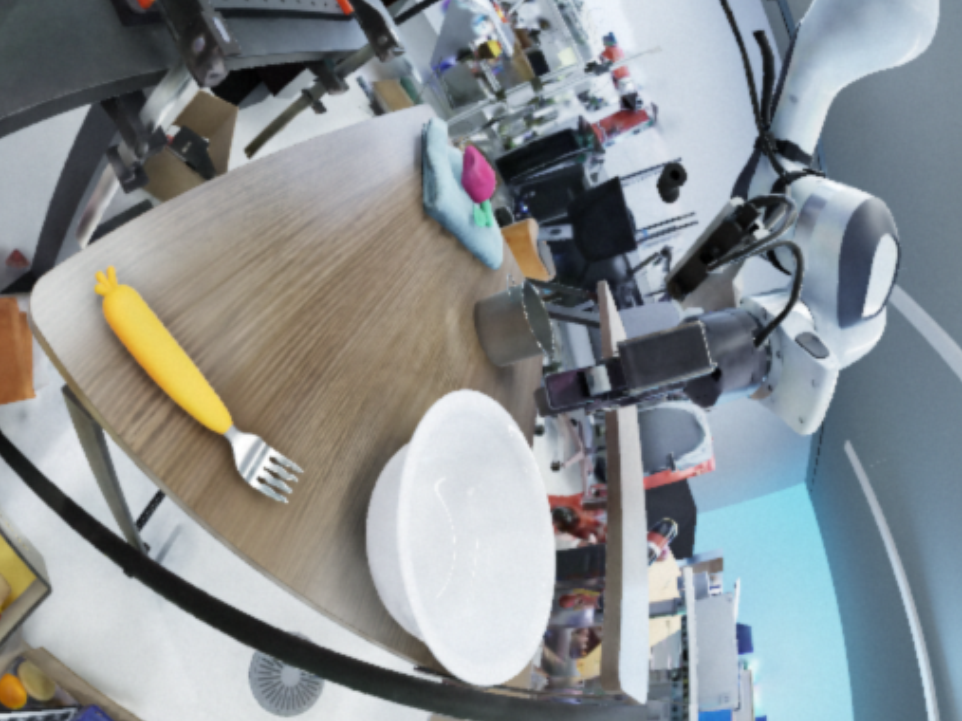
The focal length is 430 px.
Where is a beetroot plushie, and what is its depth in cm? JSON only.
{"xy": [471, 183], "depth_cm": 53.1}
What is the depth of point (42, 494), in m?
0.308
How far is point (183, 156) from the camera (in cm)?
72.6
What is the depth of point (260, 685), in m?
0.600
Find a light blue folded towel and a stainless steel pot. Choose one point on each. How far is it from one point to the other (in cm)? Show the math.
Light blue folded towel: pixel (452, 202), depth ≈ 49.2 cm
Stainless steel pot: pixel (526, 327), depth ≈ 48.5 cm
Offset in the image plane ≈ 17.0 cm
Depth offset = 49.2 - 48.5 = 0.7 cm
Straight-line distance = √(offset in the image plane² + depth offset²) = √(17.0² + 0.7²) = 17.0 cm
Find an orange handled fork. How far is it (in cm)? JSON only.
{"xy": [133, 312], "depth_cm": 14.8}
